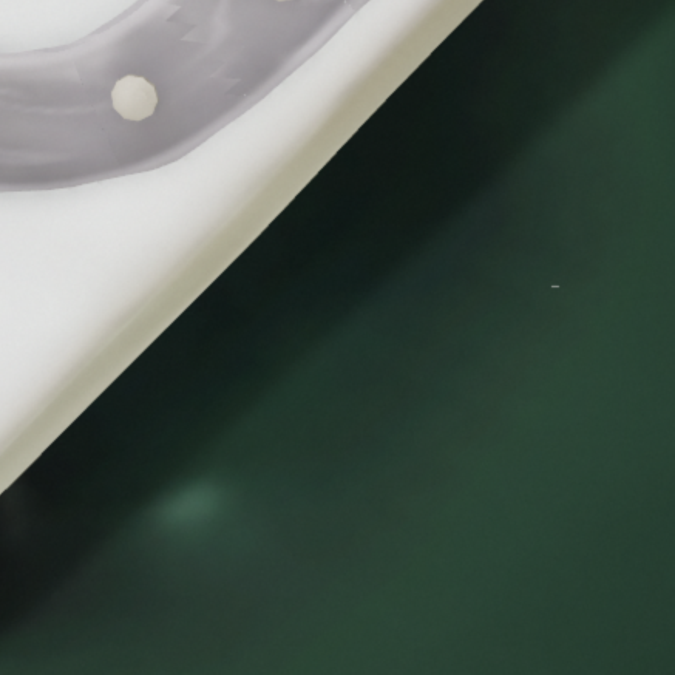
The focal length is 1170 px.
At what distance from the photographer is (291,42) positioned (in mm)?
247

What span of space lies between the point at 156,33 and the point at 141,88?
12 millimetres

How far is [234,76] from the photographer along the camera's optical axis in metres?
0.25

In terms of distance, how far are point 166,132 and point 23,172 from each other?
3.3cm

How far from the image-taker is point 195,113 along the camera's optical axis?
9.99 inches

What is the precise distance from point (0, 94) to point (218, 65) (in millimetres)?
48

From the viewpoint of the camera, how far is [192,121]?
0.26 m

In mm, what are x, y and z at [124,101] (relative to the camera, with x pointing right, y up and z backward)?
(-46, 51, -250)

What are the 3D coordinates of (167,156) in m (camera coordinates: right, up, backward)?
(-0.038, 0.040, -0.259)

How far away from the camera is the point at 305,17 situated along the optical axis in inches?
9.65

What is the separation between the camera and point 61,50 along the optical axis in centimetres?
24.8

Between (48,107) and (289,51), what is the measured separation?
0.176ft

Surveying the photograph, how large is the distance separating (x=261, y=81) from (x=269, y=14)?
0.046 feet

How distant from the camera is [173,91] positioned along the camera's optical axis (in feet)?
0.82

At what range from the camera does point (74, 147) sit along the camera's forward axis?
256 millimetres

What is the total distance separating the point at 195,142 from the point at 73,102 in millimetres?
27

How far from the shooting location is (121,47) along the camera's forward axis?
0.810 ft

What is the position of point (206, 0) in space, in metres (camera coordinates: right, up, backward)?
(-0.027, 0.070, -0.243)
